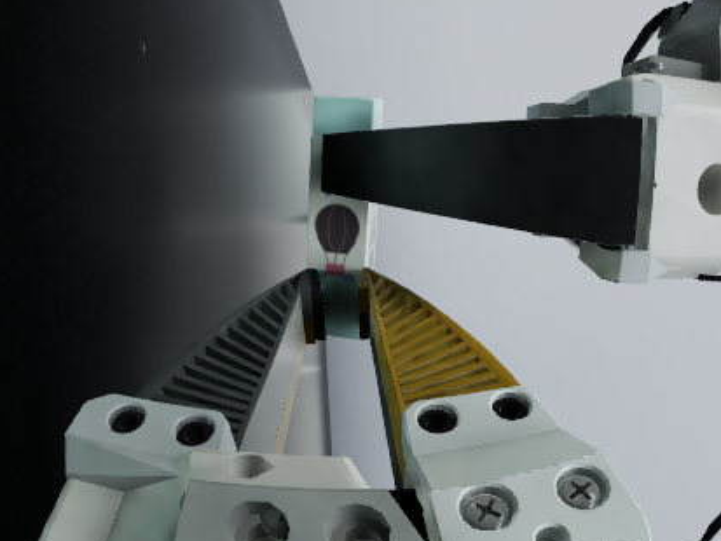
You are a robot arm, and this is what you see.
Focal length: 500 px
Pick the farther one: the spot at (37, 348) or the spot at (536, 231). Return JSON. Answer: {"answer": "spot at (37, 348)"}
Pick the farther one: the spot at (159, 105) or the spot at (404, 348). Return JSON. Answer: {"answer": "spot at (159, 105)"}
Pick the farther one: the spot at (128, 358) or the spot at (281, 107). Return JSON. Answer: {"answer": "spot at (281, 107)"}
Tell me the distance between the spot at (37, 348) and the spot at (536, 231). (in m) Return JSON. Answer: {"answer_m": 0.135}
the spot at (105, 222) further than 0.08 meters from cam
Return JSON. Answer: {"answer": true}
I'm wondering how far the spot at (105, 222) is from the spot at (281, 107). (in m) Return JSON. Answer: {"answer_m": 0.334}
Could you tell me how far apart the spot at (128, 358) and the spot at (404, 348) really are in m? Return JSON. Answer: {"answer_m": 0.133}
